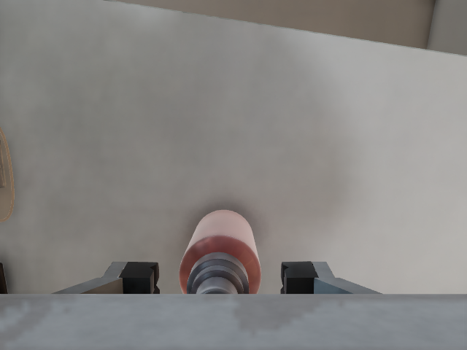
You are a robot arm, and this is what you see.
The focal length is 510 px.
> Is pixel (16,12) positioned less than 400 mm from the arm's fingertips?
yes
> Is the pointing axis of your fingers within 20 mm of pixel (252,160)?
no
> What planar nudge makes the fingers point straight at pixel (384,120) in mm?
right: 79 mm / up: 48 mm
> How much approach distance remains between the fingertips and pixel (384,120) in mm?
89 mm
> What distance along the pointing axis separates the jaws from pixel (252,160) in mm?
87 mm
